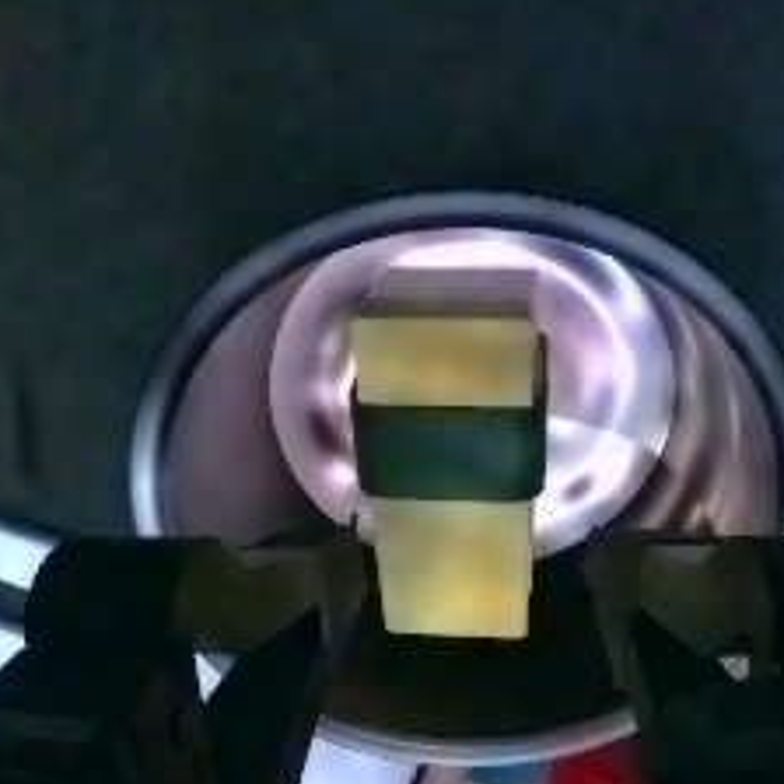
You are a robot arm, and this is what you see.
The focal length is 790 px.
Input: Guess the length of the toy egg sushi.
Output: 77 millimeters
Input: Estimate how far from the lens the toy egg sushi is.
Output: 142 millimeters
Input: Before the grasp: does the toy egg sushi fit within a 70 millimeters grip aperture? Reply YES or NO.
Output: YES
